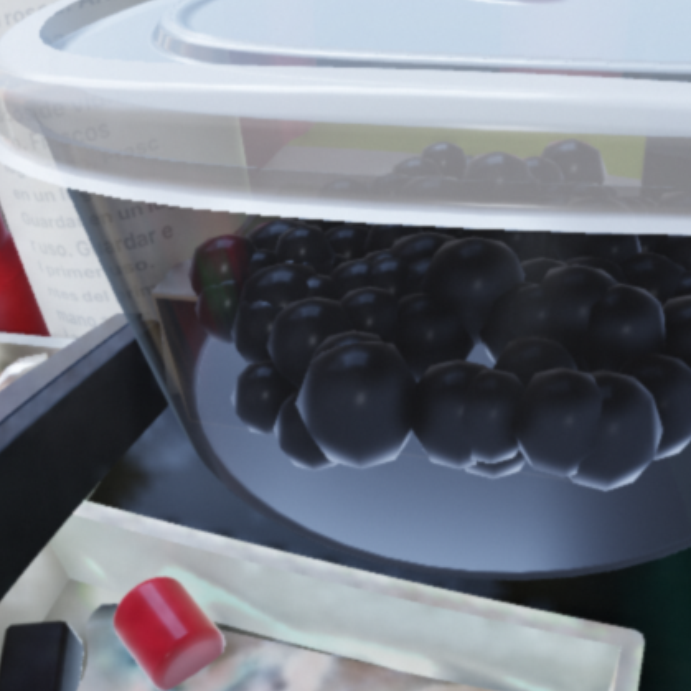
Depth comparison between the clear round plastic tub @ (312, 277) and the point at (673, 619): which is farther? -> The point at (673, 619).
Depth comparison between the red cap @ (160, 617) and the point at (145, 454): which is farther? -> The point at (145, 454).
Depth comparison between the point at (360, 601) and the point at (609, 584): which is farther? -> The point at (609, 584).
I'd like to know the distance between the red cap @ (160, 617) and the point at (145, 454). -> 8.2 cm.
